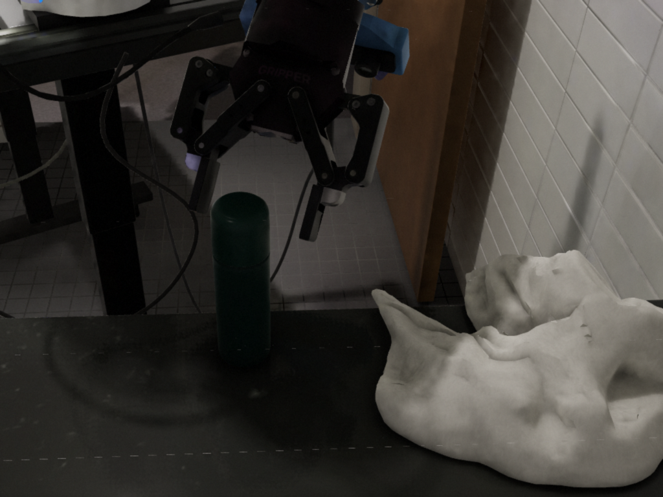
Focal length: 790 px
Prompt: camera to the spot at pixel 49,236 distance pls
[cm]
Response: 210.3

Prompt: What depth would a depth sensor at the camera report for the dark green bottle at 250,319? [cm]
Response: 54.5

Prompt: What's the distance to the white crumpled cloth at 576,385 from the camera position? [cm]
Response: 51.7

